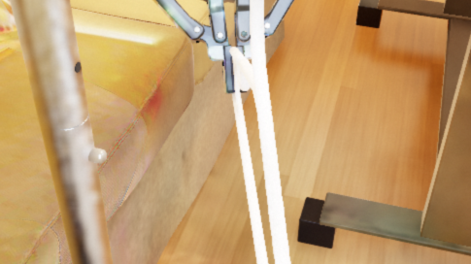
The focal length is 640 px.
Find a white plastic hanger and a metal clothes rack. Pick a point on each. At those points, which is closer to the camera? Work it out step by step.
White plastic hanger: pixel (265, 125), depth ≈ 30.0 cm
Metal clothes rack: pixel (76, 168), depth ≈ 35.1 cm
Comparison: 30.0 < 35.1
Answer: white plastic hanger
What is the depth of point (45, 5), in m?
0.286
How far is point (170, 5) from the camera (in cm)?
49.5
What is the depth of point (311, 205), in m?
1.231
